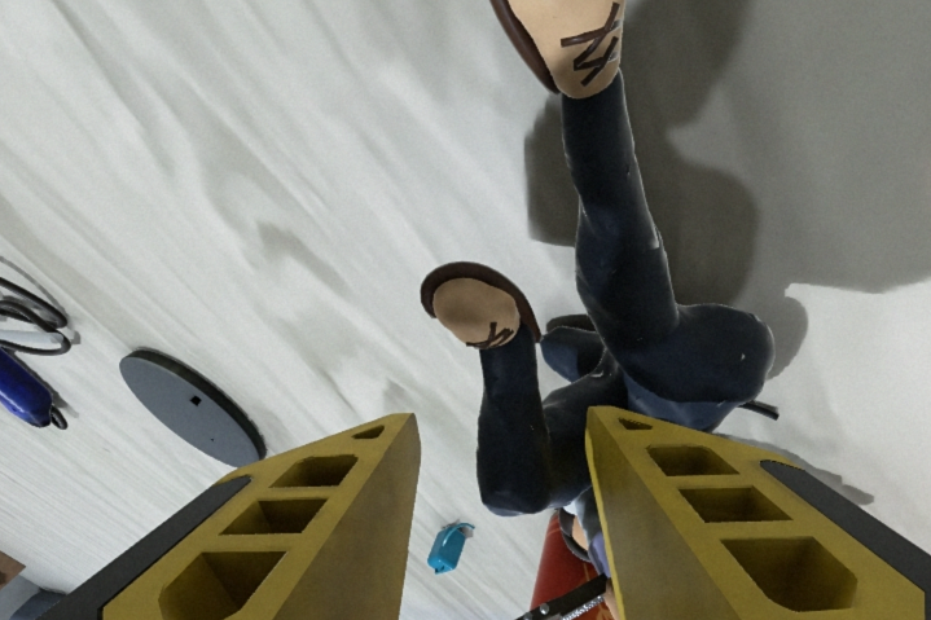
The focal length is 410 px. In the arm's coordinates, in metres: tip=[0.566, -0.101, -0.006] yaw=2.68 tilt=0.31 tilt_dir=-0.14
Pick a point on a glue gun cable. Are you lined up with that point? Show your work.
Glue gun cable: pixel (27, 295)
Where the gripper would land: (509, 405)
Gap right in the picture ≈ -0.342 m
Gap up in the picture ≈ -0.049 m (as if seen from straight overhead; perspective puts the point's pixel above the landing spot)
Picture right, in the arm's axes = (cos(yaw), sin(yaw)) = (cos(2.68), sin(2.68)) = (-0.895, 0.445)
Picture up, in the arm's axes = (-sin(yaw), cos(yaw)) = (-0.445, -0.895)
Move = gap right * picture right + gap up * picture up = -0.342 * (-0.895, 0.445) + (-0.049) * (-0.445, -0.895) = (0.328, -0.108) m
Target = tip + move = (0.566, -0.101) + (0.328, -0.108) = (0.894, -0.209) m
Distance to move = sqrt(0.328^2 + (-0.108)^2) = 0.345 m
Lined up (within 0.02 m)? 0.345 >= 0.02, so no
